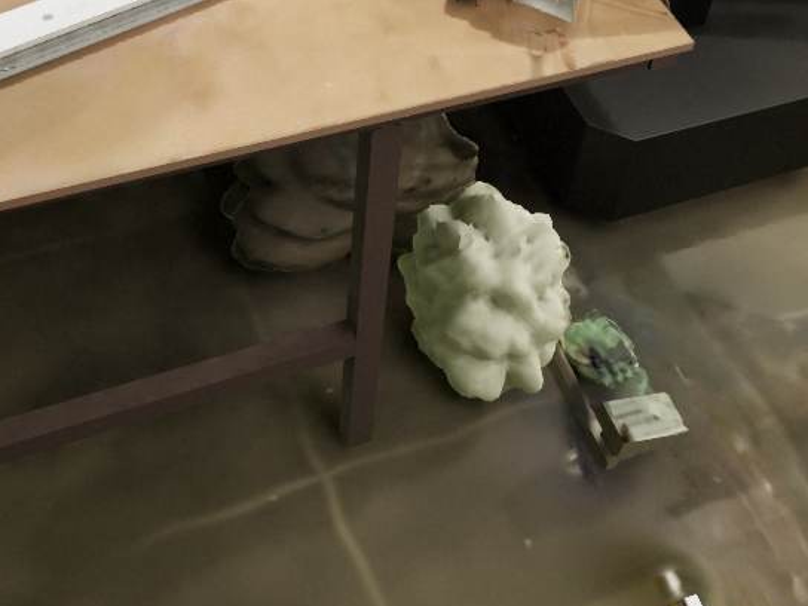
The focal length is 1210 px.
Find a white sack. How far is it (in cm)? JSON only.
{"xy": [480, 294], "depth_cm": 175.8}
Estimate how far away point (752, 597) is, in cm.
176.2
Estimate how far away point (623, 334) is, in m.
1.971
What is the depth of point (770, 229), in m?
2.278
